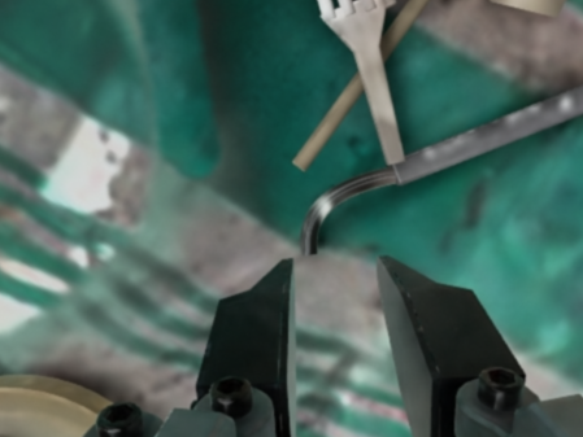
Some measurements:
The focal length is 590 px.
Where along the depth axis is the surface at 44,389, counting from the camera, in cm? The depth of the surface at 44,389 is 19.4 centimetres.
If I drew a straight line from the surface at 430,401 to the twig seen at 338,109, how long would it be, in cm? From the surface at 430,401 to the twig seen at 338,109 it is 12.9 centimetres.
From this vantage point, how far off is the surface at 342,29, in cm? Measured from the camera, the surface at 342,29 is 18.4 centimetres away.
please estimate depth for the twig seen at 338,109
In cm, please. The twig seen at 338,109 sits 19.3 centimetres from the camera.
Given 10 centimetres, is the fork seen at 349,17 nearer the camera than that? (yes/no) No.
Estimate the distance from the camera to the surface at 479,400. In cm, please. From the lens, the surface at 479,400 is about 7.0 centimetres away.
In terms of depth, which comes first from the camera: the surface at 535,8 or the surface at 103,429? Of the surface at 103,429 and the surface at 535,8, the one nearer the lens is the surface at 103,429.
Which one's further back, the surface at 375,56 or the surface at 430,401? Given the surface at 375,56 and the surface at 430,401, the farther one from the lens is the surface at 375,56.
